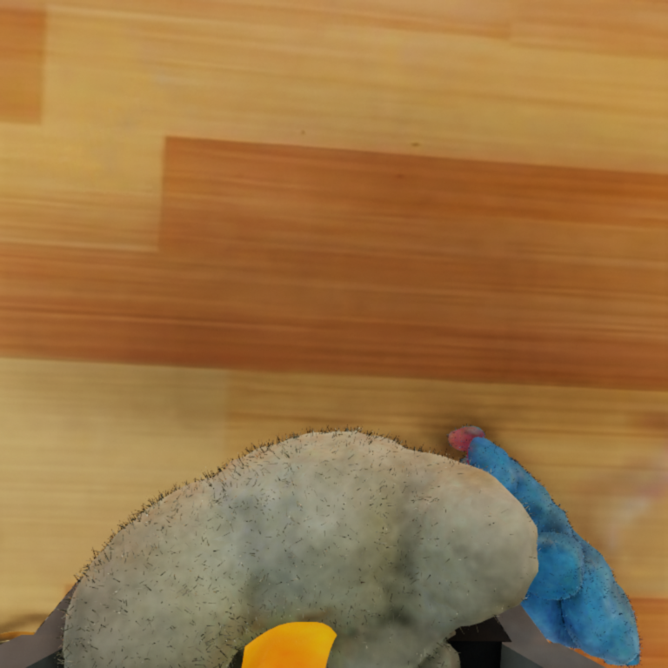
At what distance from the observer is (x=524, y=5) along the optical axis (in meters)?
0.147

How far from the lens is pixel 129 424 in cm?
14.5

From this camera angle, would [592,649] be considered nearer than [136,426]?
Yes

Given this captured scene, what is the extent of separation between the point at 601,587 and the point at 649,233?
0.310ft

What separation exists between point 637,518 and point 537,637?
0.349 ft

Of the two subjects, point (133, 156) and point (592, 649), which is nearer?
point (592, 649)

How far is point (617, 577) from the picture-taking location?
155 millimetres

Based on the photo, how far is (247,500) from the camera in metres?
0.062

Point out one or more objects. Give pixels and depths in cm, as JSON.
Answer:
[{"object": "light grey plush toy", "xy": [284, 516], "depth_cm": 6.0}]

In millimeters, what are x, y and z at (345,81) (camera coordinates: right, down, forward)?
(3, -67, 145)

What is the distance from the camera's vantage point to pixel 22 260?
0.464 ft

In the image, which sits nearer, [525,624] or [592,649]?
[525,624]

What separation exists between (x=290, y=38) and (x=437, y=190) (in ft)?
0.184

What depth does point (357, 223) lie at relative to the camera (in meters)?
0.146

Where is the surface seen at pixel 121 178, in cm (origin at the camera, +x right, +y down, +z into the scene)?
(-5.6, -4.1, 14.2)

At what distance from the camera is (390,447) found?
6.8 centimetres

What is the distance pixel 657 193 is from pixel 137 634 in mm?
163

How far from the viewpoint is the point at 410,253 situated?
148 mm
